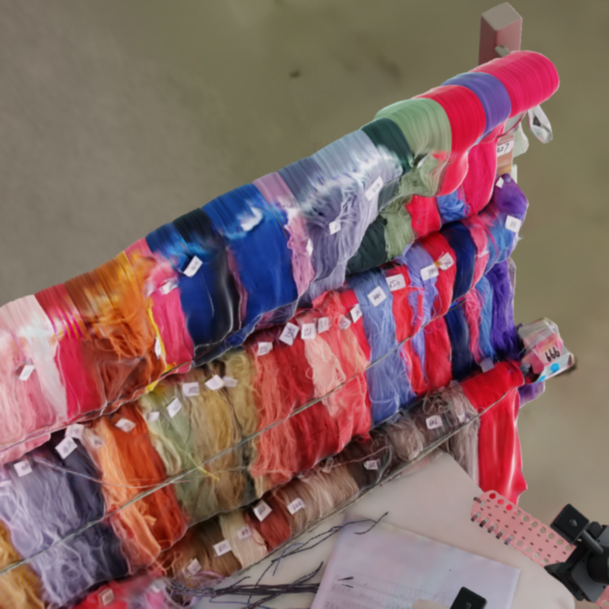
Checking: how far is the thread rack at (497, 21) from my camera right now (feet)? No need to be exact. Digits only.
7

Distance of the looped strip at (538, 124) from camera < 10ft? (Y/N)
Y.

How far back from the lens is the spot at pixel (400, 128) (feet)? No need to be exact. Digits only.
6

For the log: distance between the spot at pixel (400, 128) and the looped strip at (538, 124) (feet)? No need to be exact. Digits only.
1

